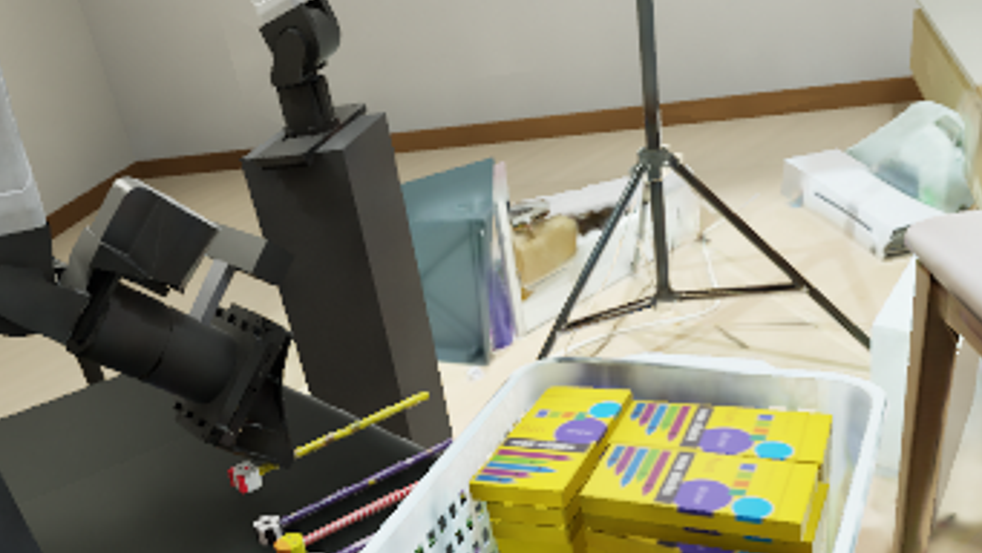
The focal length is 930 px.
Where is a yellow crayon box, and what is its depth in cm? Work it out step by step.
Location: (816, 439)
Edges: (625, 414), (829, 447)
Apparent size = √((829 - 625)² + (447 - 414)²) = 207 px
Actual size ≈ 10.5 cm
Depth = focal length × actual size / apparent size = 930 × 10.5 / 207 = 47.2 cm
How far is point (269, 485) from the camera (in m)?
0.79
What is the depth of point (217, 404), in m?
0.66
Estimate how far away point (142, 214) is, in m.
0.59
